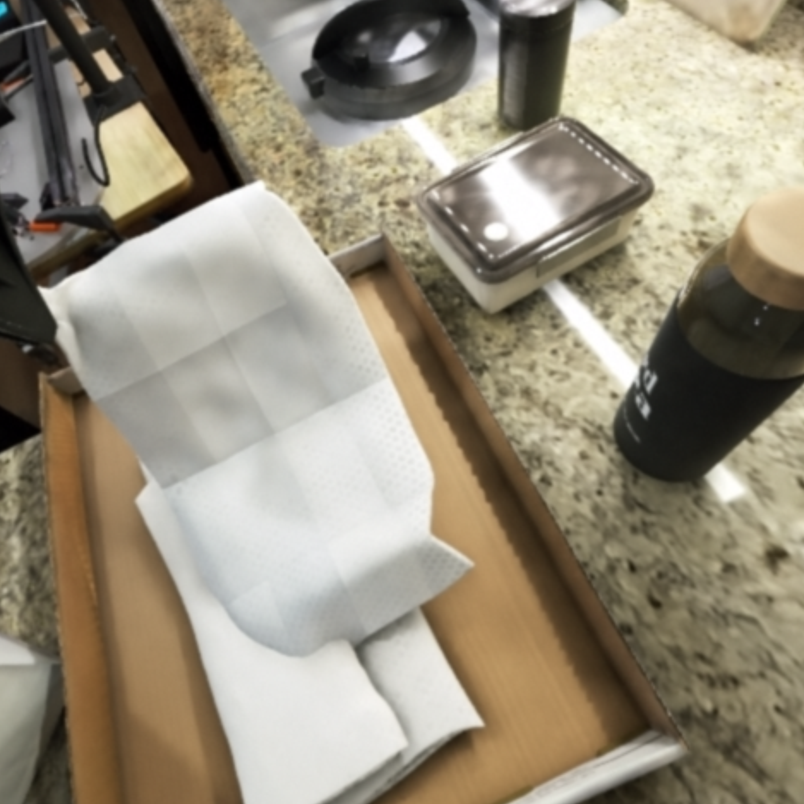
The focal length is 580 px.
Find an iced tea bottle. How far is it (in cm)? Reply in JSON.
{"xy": [741, 364], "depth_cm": 26.4}
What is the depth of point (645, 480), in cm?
40.6
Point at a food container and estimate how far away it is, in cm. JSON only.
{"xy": [530, 210], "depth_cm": 46.1}
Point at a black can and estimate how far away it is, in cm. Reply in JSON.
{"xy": [525, 14], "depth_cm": 49.9}
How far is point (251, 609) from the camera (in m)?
0.37
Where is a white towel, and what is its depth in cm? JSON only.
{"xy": [264, 499], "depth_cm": 39.3}
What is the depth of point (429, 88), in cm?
83.6
